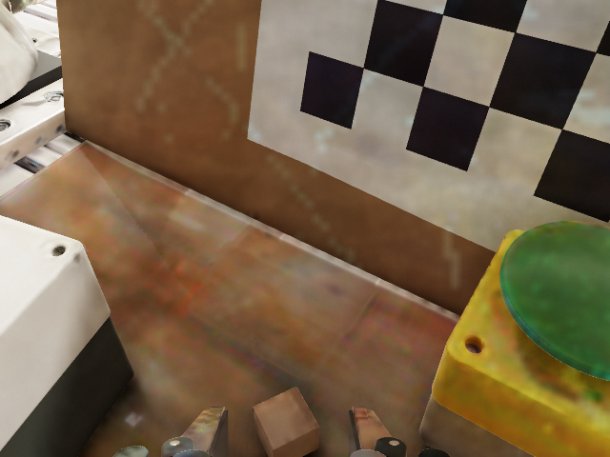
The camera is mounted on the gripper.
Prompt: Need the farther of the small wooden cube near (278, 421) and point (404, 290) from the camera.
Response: Point (404, 290).

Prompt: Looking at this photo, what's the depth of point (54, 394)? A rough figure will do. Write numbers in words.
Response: Nineteen centimetres.

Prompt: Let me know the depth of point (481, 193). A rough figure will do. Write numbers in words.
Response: Twenty-three centimetres.

